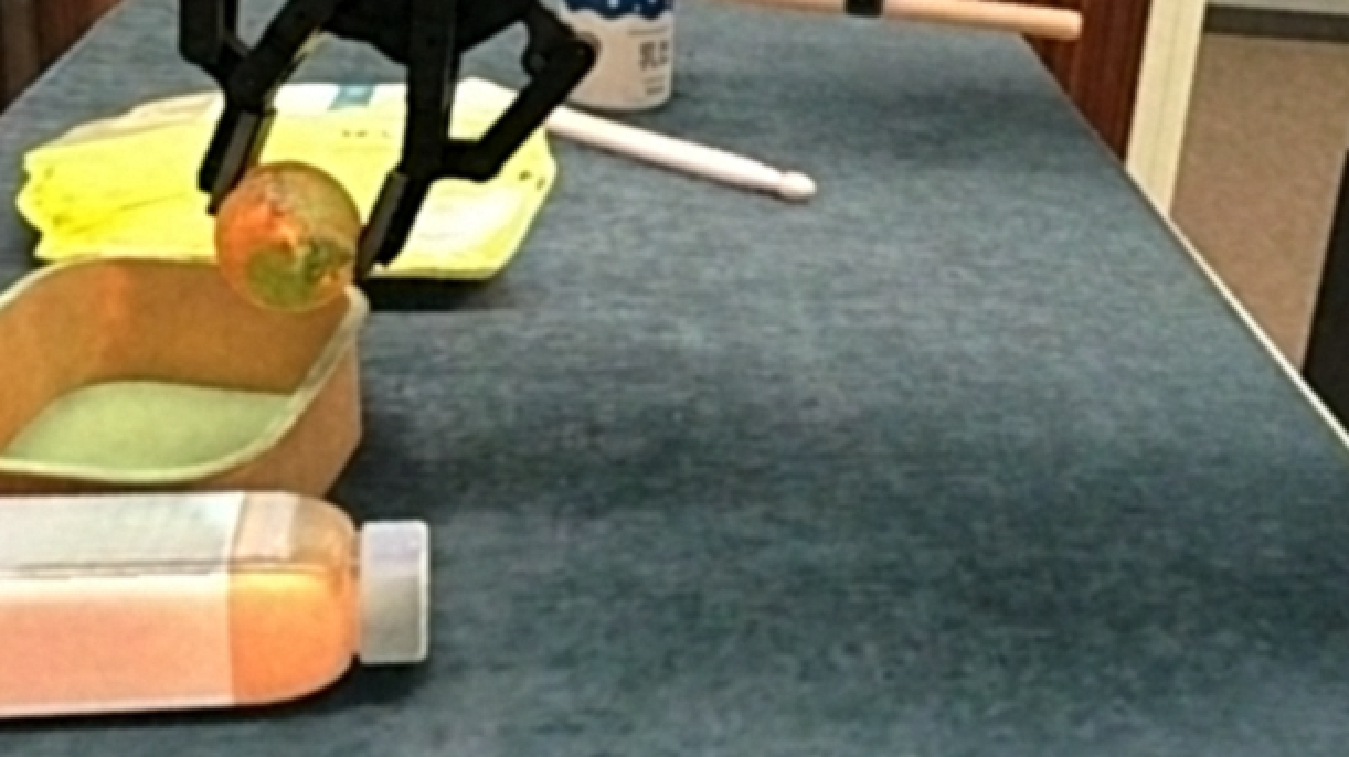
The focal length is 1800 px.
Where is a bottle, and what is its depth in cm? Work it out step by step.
Pixel: (34, 632)
Endpoints: (83, 496), (93, 712)
Apparent span = sqrt((93 - 83)**2 + (712 - 496)**2) = 216 px
Real span ~ 6.1 cm
Distance = focal length * real span / apparent span = 1800 * 6.1 / 216 = 50.8 cm
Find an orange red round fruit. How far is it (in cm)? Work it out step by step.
Pixel: (285, 239)
Endpoints: (271, 308), (302, 161)
Apparent span = sqrt((302 - 271)**2 + (308 - 161)**2) = 150 px
Real span ~ 4.8 cm
Distance = focal length * real span / apparent span = 1800 * 4.8 / 150 = 57.6 cm
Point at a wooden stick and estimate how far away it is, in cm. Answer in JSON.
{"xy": [583, 124], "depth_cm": 101.0}
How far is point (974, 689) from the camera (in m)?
0.562
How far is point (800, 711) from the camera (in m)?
0.541
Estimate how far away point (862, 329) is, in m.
0.813
